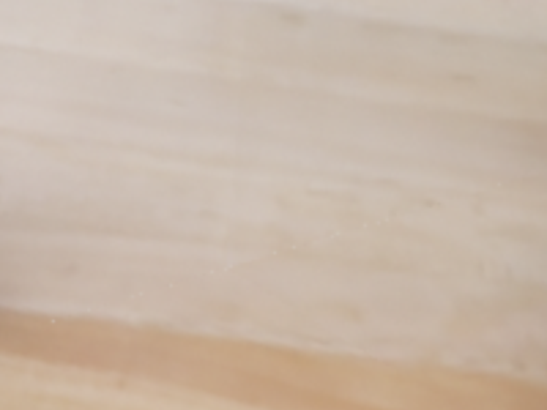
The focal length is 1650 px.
The spot at pixel (526, 138) lies at roughly 60.0 centimetres from the camera.
From where the picture was taken, the spot at pixel (50, 315) is about 52.8 centimetres away.
The spot at pixel (80, 373) is at a depth of 52.1 centimetres.
Going straight from the spot at pixel (88, 157) to the spot at pixel (80, 373) covers 7.9 centimetres.
Along the camera's viewing axis, the spot at pixel (88, 157) is 55.9 centimetres out.
Judging by eye, the spot at pixel (31, 36) is 57.8 centimetres from the camera.
The distance from the camera to the spot at pixel (389, 332) is 55.1 centimetres.
Between the spot at pixel (31, 36) and the spot at pixel (389, 332), the distance is 16.2 centimetres.
